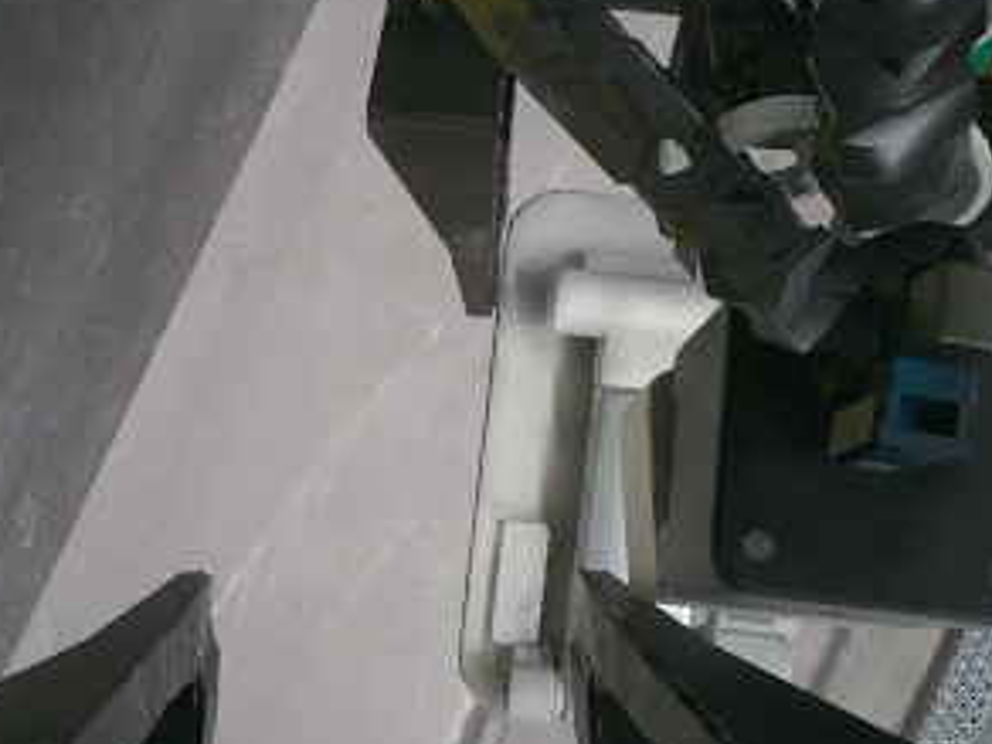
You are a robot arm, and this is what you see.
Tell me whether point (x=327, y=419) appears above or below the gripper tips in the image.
above
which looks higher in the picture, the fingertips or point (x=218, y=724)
the fingertips
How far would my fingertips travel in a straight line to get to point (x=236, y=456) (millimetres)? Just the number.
415
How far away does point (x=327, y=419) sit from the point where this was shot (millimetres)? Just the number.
569
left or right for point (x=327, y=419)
left
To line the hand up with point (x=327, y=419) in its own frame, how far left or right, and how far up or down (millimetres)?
29 left; 161 down
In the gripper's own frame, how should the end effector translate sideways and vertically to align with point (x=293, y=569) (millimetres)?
46 left; 226 down
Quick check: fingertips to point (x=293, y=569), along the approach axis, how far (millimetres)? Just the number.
338
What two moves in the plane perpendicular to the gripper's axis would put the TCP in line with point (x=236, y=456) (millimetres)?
75 left; 179 down
